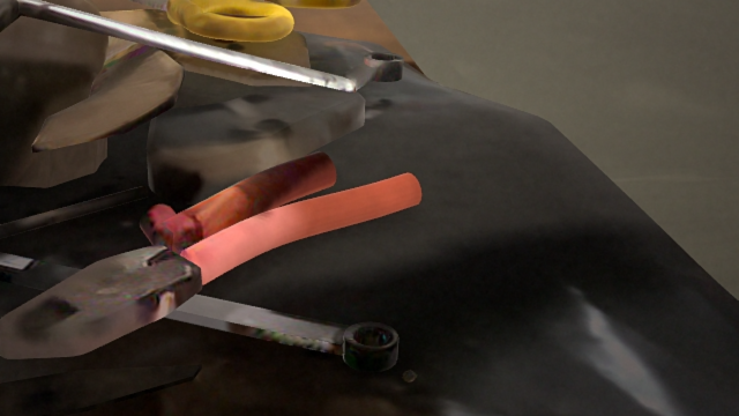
the orange handled pliers at (87, 309) camera distance (inches): 13.5
spatial distance the point at (45, 410) to the orange handled pliers at (87, 309) (inches): 1.7
measured depth of the ring wrench at (378, 343) (inches): 13.9
the point at (45, 410) z distance from camera (inches): 12.1
lens-to-thin dark rod at (117, 197) distance (inches): 17.2
depth order the point at (710, 339) vs the point at (238, 28) - farther: point at (238, 28)
camera-nearest of the point at (422, 234) and the point at (126, 310): point at (126, 310)
camera depth of the long silver wrench at (10, 9) (inches): 15.7
